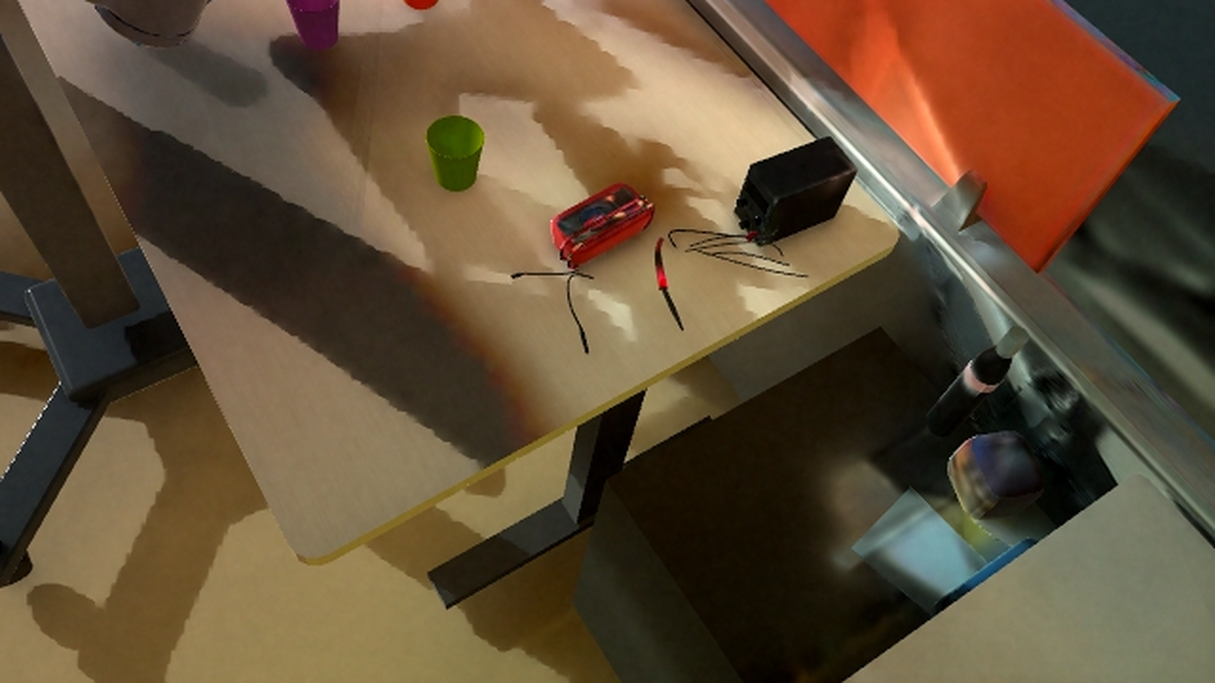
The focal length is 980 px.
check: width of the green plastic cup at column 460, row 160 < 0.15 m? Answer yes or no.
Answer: yes
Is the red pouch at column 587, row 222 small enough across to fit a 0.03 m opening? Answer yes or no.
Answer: no
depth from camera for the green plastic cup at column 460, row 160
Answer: 1.28 m
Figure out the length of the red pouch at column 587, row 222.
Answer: 0.14 m
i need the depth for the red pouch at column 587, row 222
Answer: 1.28 m
